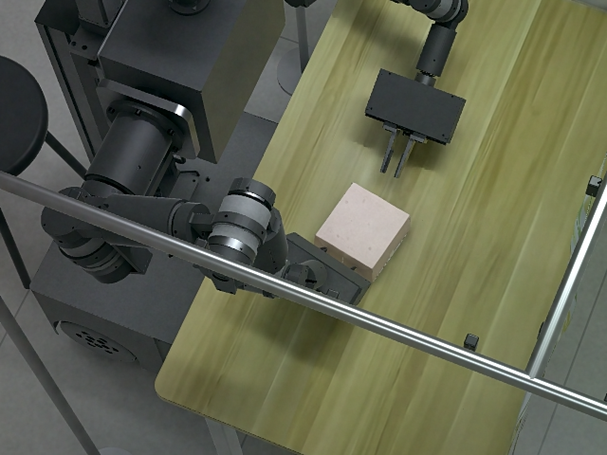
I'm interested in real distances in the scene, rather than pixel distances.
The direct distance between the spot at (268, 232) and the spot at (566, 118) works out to 3 feet.
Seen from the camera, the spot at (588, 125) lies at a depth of 9 feet.
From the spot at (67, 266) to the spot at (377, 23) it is 3 feet.
